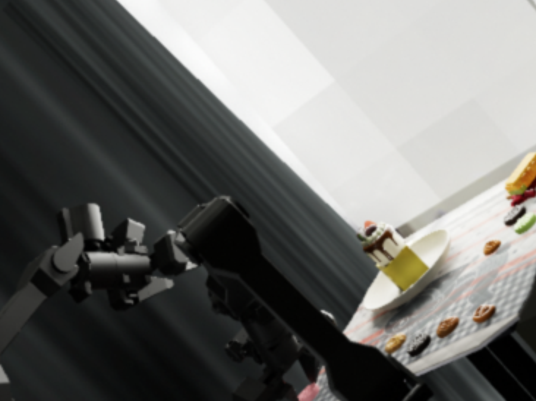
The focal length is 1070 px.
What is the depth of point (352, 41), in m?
2.02
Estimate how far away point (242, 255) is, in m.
1.26
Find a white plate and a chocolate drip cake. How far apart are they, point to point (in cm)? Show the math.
White plate: pixel (384, 294), depth ≈ 188.1 cm
Chocolate drip cake: pixel (378, 240), depth ≈ 180.0 cm
Offset across the image ≈ 10.7 cm
Depth offset = 188.1 - 180.0 = 8.1 cm
Straight-line distance = sqrt(offset across the image^2 + depth offset^2) = sqrt(10.7^2 + 8.1^2) = 13.4 cm
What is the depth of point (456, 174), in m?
2.08
